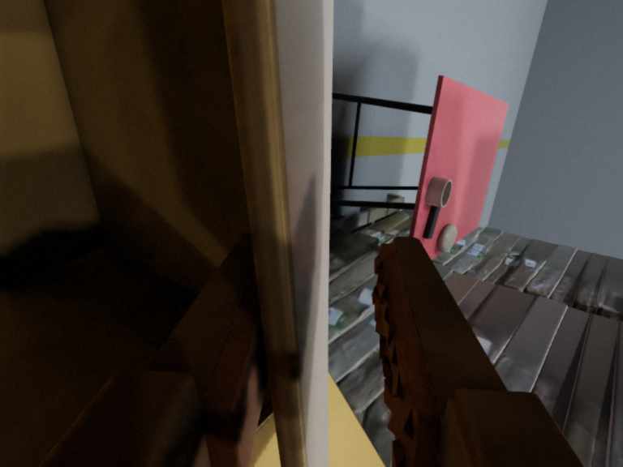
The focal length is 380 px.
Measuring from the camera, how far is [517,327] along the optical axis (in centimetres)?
121.3

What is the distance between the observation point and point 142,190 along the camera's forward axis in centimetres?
28.6

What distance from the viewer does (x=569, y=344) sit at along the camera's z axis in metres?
1.148

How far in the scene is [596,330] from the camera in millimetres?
1226

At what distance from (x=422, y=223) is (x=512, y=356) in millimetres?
450

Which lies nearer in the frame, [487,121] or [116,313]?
[116,313]

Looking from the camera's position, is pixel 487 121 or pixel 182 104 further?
pixel 487 121

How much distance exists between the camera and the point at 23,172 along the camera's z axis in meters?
0.292

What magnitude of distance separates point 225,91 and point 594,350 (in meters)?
1.336

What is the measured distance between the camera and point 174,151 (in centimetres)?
24.3

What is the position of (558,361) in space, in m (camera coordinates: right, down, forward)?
(0.697, 0.361, 1.069)

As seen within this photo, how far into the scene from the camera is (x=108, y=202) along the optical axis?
0.327 metres

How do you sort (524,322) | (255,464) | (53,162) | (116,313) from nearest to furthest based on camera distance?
(255,464) < (116,313) < (53,162) < (524,322)

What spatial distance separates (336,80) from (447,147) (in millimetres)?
924

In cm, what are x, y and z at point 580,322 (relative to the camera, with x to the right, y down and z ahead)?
(90.9, 30.0, 128.0)

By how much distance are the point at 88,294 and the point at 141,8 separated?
8.11 inches

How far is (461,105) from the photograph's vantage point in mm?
1166

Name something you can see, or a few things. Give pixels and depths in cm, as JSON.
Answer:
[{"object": "black rectangular bar", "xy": [433, 208], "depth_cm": 118.6}]
